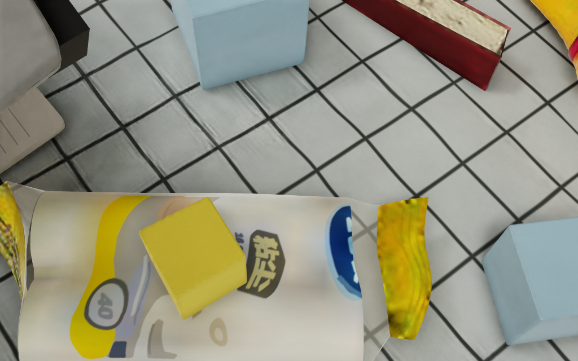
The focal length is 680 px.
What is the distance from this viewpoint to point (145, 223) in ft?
1.101

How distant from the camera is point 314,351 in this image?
0.313m

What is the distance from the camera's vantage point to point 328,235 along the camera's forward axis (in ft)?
1.104

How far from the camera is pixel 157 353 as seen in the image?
312 mm

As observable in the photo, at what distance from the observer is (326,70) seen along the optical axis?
442 mm

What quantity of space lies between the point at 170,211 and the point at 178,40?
155 mm

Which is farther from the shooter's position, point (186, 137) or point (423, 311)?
point (186, 137)

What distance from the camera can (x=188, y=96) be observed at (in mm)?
428

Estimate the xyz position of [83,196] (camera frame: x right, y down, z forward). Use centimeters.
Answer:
(-10.5, 0.8, 34.7)

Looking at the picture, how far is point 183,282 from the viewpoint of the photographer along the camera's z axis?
0.940ft

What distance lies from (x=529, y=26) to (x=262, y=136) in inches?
8.04

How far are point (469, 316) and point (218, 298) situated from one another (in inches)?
5.61

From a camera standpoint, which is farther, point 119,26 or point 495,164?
point 119,26

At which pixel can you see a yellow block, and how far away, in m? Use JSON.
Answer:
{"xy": [196, 258], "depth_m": 0.291}

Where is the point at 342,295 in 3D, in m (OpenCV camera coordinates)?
(0.025, 0.055, 0.323)

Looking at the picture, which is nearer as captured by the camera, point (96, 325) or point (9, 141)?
point (96, 325)

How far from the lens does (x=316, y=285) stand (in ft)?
1.068

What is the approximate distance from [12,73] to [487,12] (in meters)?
0.376
